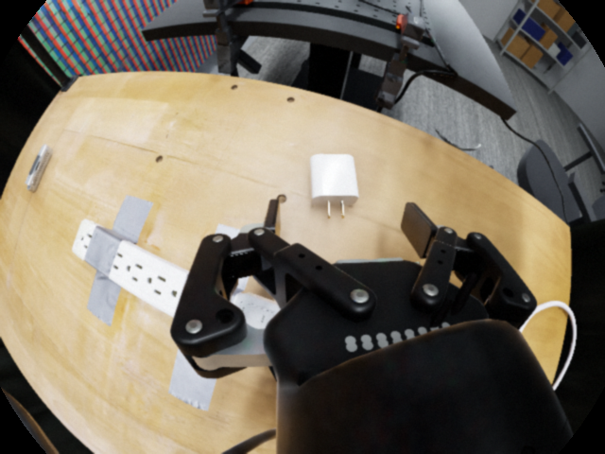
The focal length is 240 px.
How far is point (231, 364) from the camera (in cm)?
6.5
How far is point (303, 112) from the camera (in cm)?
25.5
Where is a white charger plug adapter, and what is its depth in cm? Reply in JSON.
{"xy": [325, 181], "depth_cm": 20.1}
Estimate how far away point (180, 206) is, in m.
0.22
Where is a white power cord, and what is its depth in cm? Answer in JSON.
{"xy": [538, 307], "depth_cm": 19.1}
